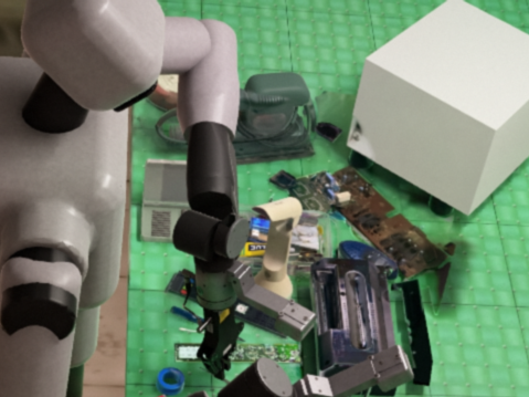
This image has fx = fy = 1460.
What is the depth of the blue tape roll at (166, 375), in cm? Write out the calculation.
Real size ≈ 4.4 cm
Edge pixels: (170, 367), (170, 395)
Size in pixels = 395 − 367 = 28 px
Depth = focal length × real size / size in pixels = 1460 × 4.4 / 28 = 229.4 cm
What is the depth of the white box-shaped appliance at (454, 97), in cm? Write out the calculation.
Real size ≈ 32.2 cm
Edge pixels: (411, 182), (496, 17)
Size in pixels = √((496 − 411)² + (182 − 17)²) = 186 px
Depth = focal length × real size / size in pixels = 1460 × 32.2 / 186 = 252.8 cm
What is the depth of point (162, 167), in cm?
239.5
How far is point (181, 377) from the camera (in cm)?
216.7
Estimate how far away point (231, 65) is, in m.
2.134
